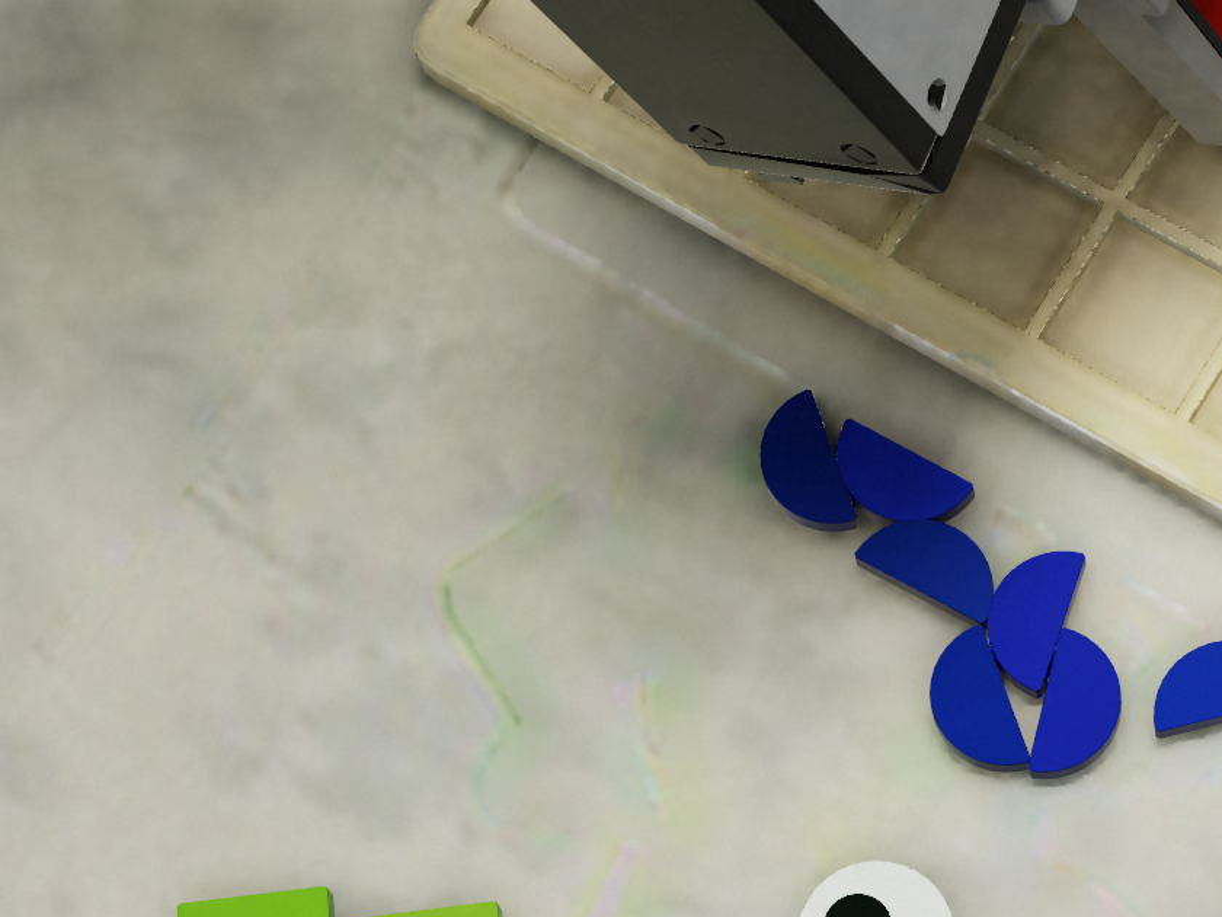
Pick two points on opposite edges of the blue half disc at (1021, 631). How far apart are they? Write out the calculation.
Physical size ≈ 2.2 cm
Edge pixels: (1006, 678), (1049, 551)
Size in the image = sqrt((1049 - 1006)^2 + (678 - 551)^2) = 134 px
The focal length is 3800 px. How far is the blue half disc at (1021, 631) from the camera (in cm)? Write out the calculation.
Distance = focal length * physical size / size in the image = 3800 * 2.2 / 134 = 62.4 cm
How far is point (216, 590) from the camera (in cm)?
64.0
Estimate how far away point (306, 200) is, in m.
0.661
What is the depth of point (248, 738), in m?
0.631
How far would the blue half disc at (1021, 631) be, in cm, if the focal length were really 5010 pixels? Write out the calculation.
Distance = focal length * physical size / size in the image = 5010 * 2.2 / 134 = 82.3 cm
